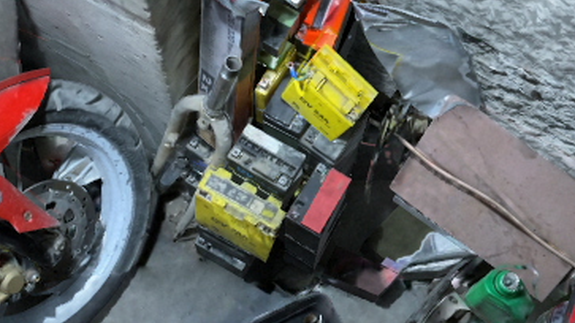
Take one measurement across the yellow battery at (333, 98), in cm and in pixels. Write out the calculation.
Physical span: about 11.4 cm
Edges: (302, 68), (356, 120)
Span in pixels = sqrt((356 - 302)^2 + (120 - 68)^2) = 75 px
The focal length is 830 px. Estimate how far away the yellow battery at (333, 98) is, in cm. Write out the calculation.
Distance from the camera = focal length * physical span / span in pixels = 830 * 11.4 / 75 = 126.2 cm
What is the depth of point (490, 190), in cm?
144.7
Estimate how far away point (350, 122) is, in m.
1.243
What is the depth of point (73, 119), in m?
1.328
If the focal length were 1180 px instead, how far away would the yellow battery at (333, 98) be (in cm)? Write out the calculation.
Distance from the camera = focal length * physical span / span in pixels = 1180 * 11.4 / 75 = 179.4 cm
